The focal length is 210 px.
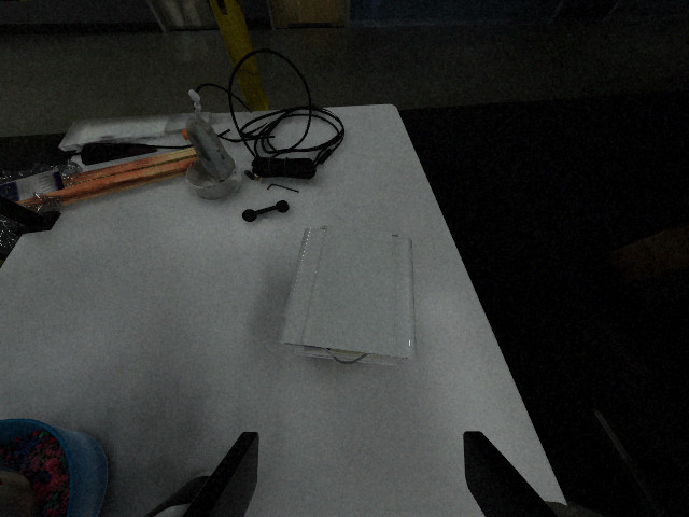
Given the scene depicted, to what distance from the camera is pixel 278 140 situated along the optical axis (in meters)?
0.49

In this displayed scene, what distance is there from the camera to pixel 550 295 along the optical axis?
1.15m

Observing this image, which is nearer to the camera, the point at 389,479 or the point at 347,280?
the point at 347,280

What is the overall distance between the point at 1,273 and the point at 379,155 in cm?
69.8

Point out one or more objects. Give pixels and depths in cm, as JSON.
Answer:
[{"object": "white box", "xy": [375, 305], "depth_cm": 18.1}, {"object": "long flat grey slab", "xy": [85, 129], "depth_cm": 47.7}, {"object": "blue bowl", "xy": [81, 453], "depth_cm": 20.2}, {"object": "round whitish container", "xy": [226, 176], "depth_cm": 41.5}]

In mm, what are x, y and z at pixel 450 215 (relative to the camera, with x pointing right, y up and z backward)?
(708, 284, -1386)

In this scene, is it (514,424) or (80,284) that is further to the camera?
(80,284)

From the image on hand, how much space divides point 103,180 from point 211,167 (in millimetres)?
211

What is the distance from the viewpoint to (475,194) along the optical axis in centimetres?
147.8

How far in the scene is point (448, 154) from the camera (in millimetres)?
1663

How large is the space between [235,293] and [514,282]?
142.6 cm

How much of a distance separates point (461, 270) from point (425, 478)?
279 mm

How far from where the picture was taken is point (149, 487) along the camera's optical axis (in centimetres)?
22.8

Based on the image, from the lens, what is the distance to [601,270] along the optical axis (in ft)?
4.03

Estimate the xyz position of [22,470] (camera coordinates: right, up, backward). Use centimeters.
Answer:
(-31.4, -20.6, -20.2)

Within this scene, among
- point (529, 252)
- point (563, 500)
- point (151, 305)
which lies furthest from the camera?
point (529, 252)

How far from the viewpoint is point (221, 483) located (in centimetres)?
6.3

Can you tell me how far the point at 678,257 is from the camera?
1009 mm
